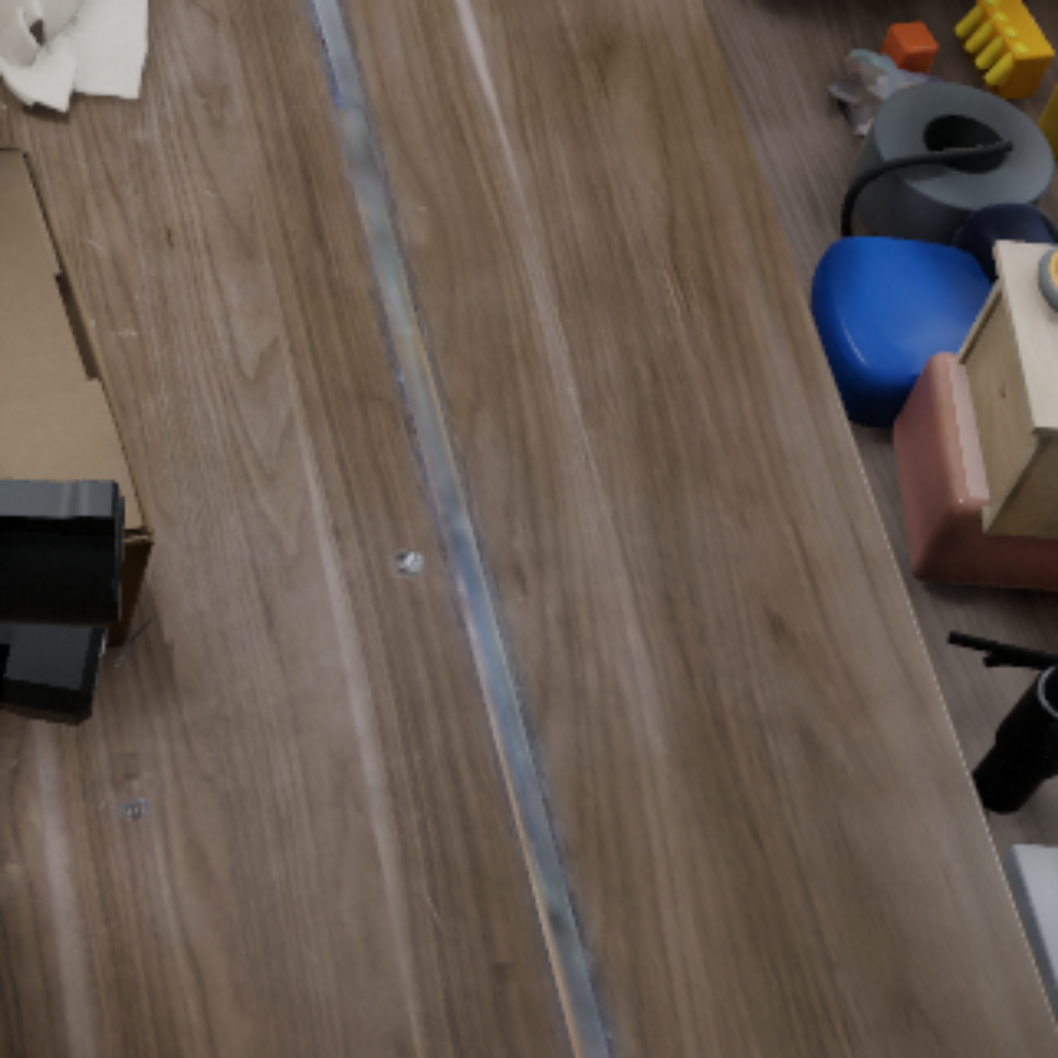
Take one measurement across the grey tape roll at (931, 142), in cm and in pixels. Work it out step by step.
Actual span: about 13.5 cm
Opposite edges: (854, 158), (1054, 171)
Apparent span = sqrt((1054 - 854)^2 + (171 - 158)^2) = 200 px
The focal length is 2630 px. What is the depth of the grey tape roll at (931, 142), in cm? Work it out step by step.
Depth = focal length * actual span / apparent span = 2630 * 13.5 / 200 = 177.5 cm
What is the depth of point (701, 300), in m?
1.660
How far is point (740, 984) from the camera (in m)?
1.377
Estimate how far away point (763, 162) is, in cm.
187.1
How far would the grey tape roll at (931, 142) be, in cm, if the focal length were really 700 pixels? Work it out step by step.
Depth = focal length * actual span / apparent span = 700 * 13.5 / 200 = 47.2 cm
